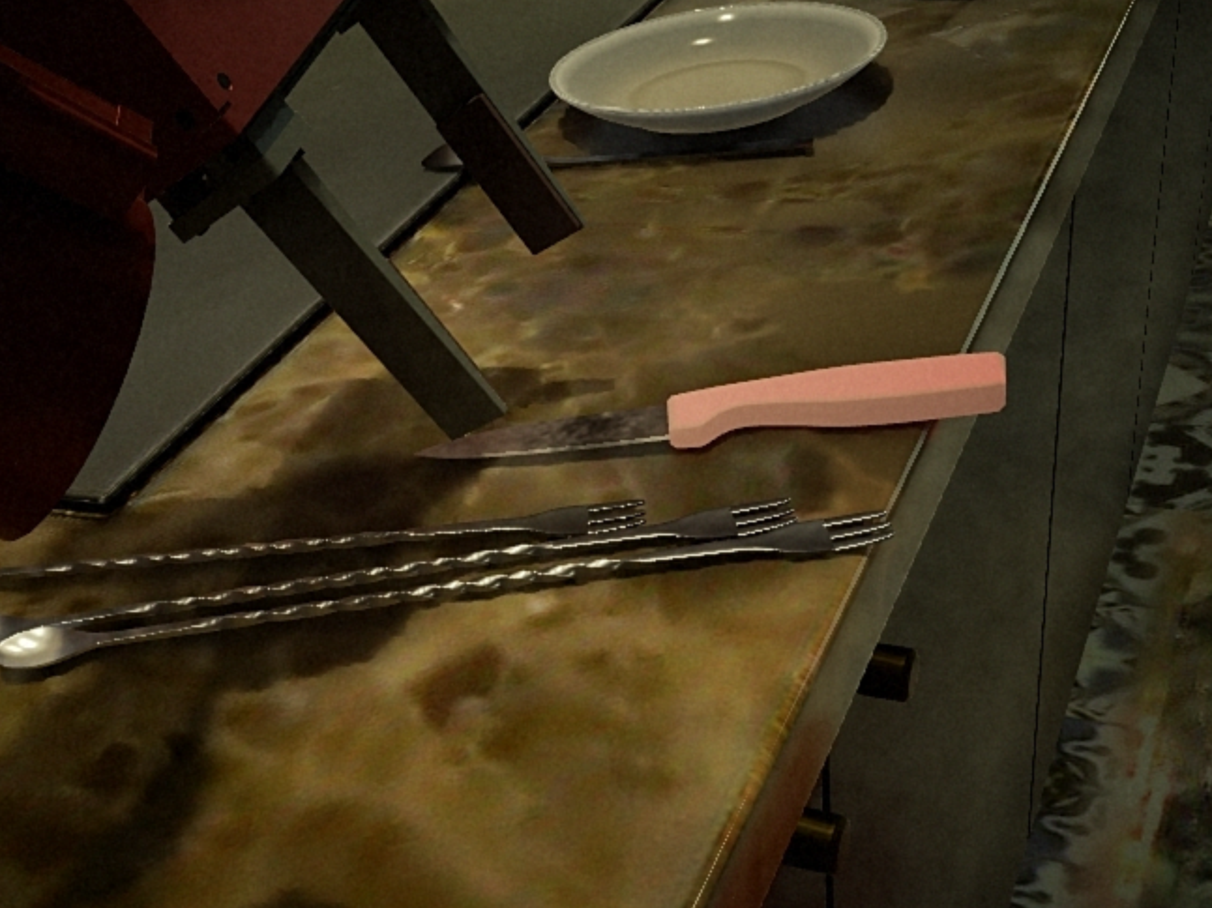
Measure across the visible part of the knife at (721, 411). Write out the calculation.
Actual size: about 18.0 cm
Opposite edges: (433, 445), (1005, 379)
Size in pixels = sqrt((1005 - 433)^2 + (445 - 379)^2) = 576 px
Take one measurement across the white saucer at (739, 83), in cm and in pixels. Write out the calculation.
Actual size: about 15.4 cm
Opposite edges: (558, 95), (885, 40)
Size in pixels = sqrt((885 - 558)^2 + (95 - 40)^2) = 332 px
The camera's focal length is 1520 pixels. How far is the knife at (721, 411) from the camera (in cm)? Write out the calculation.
Depth = focal length * actual size / size in pixels = 1520 * 18.0 / 576 = 47.5 cm
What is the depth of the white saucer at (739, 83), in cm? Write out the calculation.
Depth = focal length * actual size / size in pixels = 1520 * 15.4 / 332 = 70.5 cm
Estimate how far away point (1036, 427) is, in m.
0.952
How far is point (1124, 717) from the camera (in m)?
1.488
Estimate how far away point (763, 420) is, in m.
0.481
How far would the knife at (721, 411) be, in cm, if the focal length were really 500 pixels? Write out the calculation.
Depth = focal length * actual size / size in pixels = 500 * 18.0 / 576 = 15.6 cm
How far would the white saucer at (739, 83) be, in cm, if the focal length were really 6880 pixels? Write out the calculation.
Depth = focal length * actual size / size in pixels = 6880 * 15.4 / 332 = 319.1 cm
